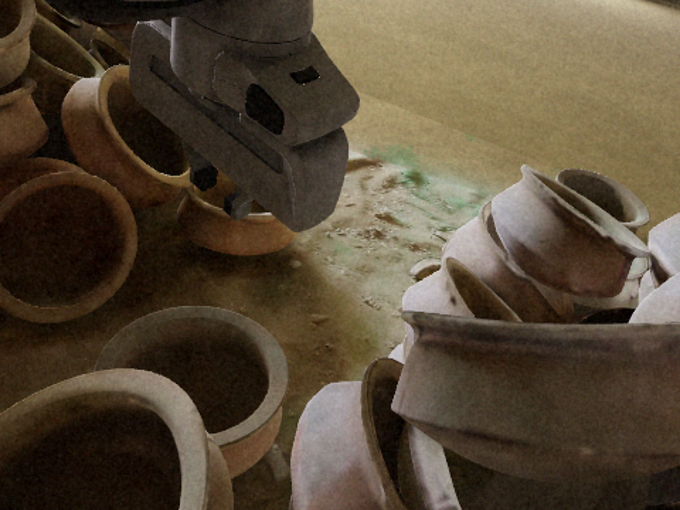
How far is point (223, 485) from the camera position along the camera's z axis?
0.30m

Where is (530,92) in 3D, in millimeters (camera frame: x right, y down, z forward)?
(468, -398, 1373)

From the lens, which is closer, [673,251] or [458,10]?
[673,251]

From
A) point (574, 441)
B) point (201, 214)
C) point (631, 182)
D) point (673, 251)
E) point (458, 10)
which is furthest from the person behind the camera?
point (458, 10)

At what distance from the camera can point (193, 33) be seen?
0.34 metres

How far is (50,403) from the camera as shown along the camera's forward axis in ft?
0.98

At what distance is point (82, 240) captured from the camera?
0.54 m

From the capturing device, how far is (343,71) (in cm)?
122.8

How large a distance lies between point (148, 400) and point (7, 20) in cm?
41.4

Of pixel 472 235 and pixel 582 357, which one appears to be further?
pixel 472 235

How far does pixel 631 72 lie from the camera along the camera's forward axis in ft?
5.79

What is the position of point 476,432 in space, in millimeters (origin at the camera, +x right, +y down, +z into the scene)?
(51, 66, 209)

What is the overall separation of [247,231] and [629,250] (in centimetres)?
35.4

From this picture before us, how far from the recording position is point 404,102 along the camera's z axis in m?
1.14

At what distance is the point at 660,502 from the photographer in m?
0.37

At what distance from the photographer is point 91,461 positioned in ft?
1.09

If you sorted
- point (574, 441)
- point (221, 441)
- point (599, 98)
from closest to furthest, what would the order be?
point (574, 441), point (221, 441), point (599, 98)

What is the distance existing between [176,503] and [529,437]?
0.687 feet

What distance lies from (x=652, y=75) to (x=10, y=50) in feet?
6.17

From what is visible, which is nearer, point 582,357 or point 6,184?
point 582,357

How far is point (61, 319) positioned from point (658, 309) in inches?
17.84

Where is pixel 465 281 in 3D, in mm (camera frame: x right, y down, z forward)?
(103, 22, 461)

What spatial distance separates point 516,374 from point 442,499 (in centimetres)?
11.1
